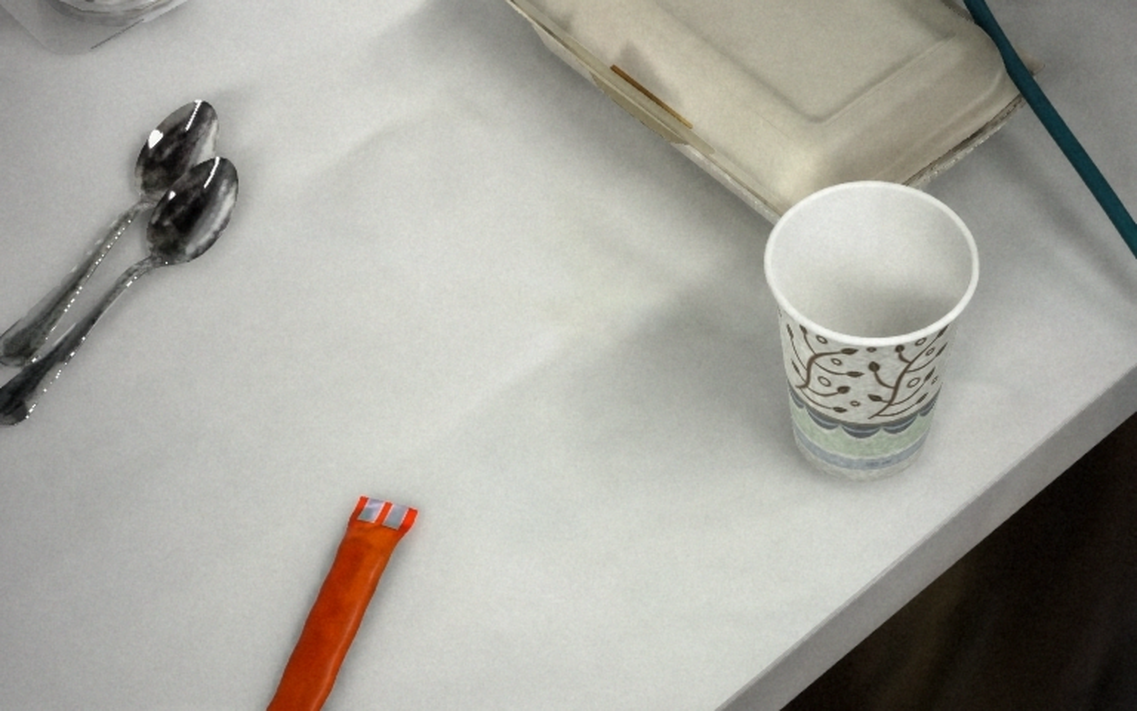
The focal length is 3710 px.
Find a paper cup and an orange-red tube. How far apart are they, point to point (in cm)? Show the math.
Paper cup: pixel (880, 254), depth ≈ 158.8 cm
Orange-red tube: pixel (299, 692), depth ≈ 152.7 cm
Gap across the image ≈ 30.4 cm
Depth gap = 158.8 - 152.7 = 6.1 cm
Straight-line distance = √(gap across the image² + depth gap²) = √(30.4² + 6.1²) = 31.0 cm
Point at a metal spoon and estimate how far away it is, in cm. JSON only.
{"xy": [153, 168], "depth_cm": 172.4}
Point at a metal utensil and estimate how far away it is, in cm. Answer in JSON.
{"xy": [202, 224], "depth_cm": 170.1}
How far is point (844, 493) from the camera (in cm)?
160.2
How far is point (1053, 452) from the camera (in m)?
1.633
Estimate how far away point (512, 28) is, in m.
1.785
